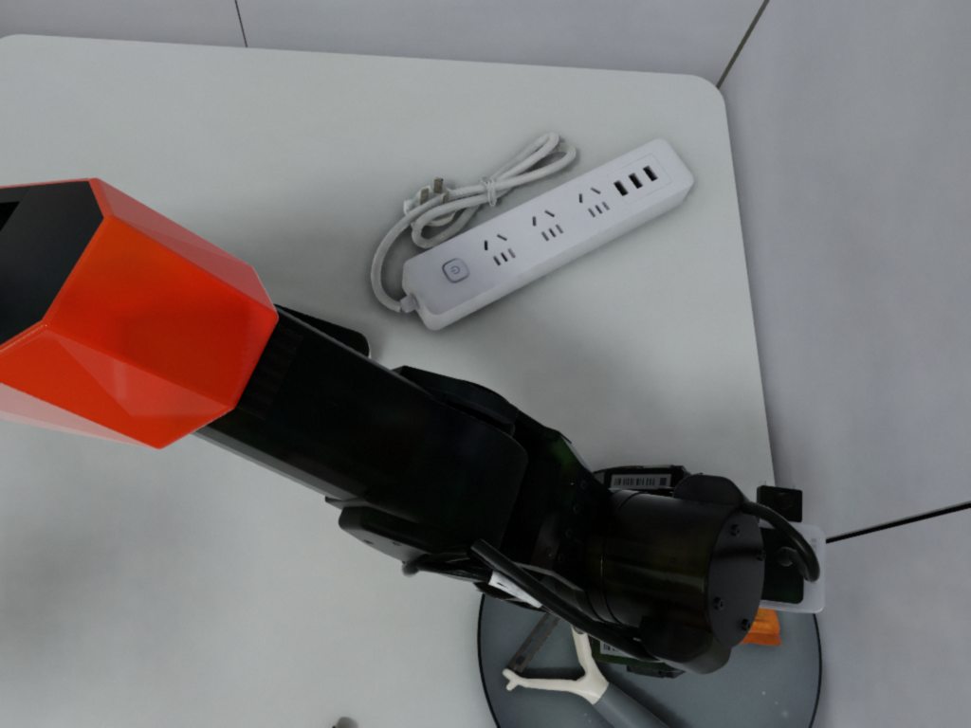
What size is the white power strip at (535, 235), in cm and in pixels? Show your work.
Physical span ~ 24.6 cm
Edge pixels: (401, 306), (681, 160)
Apparent span = sqrt((681 - 401)**2 + (306 - 160)**2) = 316 px
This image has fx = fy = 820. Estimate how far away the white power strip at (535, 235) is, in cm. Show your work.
Depth = focal length * physical span / apparent span = 820 * 24.6 / 316 = 63.8 cm
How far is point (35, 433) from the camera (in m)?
0.549
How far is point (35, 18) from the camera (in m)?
0.637
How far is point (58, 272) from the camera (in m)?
0.260
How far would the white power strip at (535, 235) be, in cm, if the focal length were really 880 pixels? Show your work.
Depth = focal length * physical span / apparent span = 880 * 24.6 / 316 = 68.5 cm
